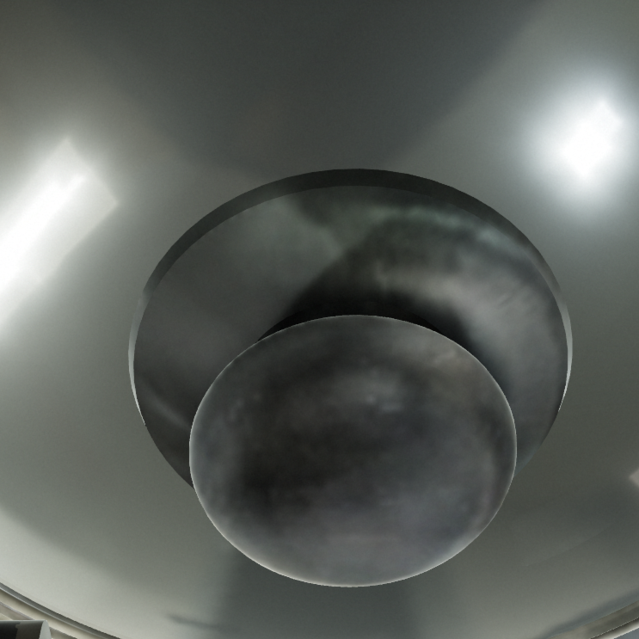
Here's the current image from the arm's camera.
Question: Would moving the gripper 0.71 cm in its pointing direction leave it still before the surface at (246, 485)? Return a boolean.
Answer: True

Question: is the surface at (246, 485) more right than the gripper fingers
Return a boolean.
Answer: False

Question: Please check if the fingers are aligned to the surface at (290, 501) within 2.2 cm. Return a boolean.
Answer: True

